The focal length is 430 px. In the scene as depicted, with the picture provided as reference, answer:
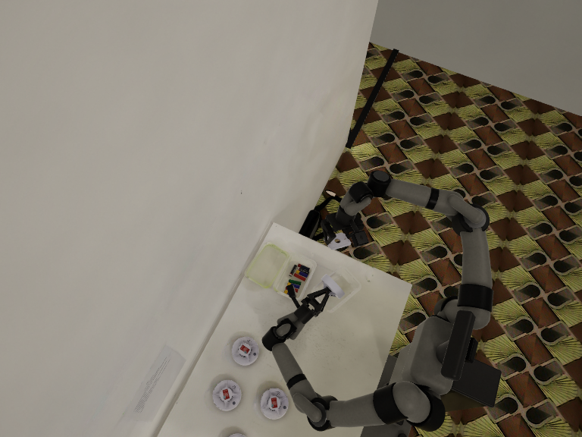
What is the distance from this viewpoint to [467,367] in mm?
1243

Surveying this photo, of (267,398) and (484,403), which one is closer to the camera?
(484,403)

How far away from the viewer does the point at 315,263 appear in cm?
163.8

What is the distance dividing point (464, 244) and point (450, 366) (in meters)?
0.355

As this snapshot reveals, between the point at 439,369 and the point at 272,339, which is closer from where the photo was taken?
the point at 439,369

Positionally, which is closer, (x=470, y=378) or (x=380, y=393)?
(x=380, y=393)

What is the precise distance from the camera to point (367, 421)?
1.107 metres

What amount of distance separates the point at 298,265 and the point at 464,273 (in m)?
0.669

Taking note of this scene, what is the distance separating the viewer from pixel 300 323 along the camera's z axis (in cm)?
145.0

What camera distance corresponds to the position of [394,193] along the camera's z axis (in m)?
1.244

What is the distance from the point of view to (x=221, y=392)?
1.426 metres

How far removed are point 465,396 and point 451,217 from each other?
52.1 cm

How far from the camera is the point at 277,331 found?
1.379 meters

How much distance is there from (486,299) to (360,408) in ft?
1.449

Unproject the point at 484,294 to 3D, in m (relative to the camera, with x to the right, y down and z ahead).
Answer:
(0.515, 0.203, 1.134)

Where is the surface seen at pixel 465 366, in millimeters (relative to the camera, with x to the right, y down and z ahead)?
(509, 432, 1243)

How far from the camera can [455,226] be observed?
123.7 centimetres
